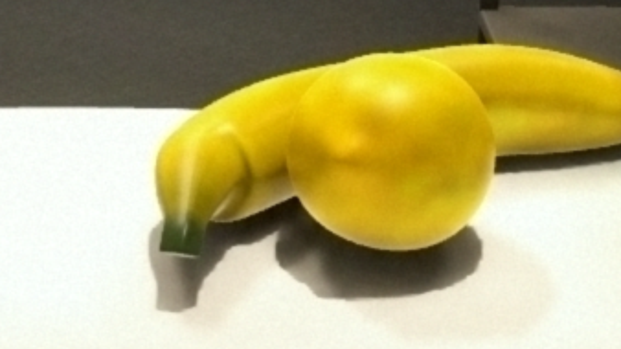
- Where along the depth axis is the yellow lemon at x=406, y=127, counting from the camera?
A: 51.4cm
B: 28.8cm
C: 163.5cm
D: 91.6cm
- B
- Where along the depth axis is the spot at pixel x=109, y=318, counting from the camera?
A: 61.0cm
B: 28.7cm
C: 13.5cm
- B
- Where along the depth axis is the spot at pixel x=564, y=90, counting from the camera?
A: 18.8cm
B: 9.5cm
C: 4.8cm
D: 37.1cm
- D
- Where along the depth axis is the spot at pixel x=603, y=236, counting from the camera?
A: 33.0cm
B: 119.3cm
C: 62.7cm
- A
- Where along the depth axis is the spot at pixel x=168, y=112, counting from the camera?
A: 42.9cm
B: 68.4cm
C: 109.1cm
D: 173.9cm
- A
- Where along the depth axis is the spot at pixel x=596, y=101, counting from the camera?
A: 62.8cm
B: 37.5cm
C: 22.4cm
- B
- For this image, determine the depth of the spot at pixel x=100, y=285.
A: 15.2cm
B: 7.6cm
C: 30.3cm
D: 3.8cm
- C
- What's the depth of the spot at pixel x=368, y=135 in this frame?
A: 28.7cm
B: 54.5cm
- A
